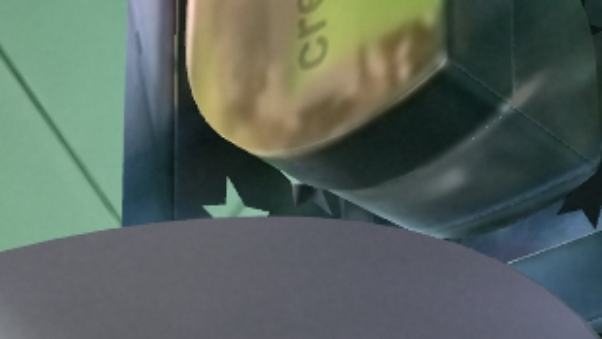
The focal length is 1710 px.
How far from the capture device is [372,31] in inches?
8.60

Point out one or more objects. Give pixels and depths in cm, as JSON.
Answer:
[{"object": "cream jar", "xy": [544, 171], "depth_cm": 23.1}]

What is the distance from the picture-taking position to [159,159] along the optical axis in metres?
0.238

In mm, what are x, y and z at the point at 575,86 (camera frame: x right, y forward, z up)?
(38, 235, 11)

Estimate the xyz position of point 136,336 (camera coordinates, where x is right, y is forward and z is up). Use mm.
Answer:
(-11, 109, -11)

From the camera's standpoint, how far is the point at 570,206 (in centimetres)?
28.7

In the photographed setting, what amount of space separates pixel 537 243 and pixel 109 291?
13.3 cm

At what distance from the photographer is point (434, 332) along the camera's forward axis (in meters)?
0.109

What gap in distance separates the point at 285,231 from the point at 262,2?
121 mm

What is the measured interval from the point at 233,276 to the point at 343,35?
11.1 cm

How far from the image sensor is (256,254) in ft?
0.379

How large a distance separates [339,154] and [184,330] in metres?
0.112

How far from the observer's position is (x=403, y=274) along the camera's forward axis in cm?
11.4

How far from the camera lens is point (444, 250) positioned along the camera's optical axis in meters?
0.116

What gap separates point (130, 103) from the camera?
247 mm
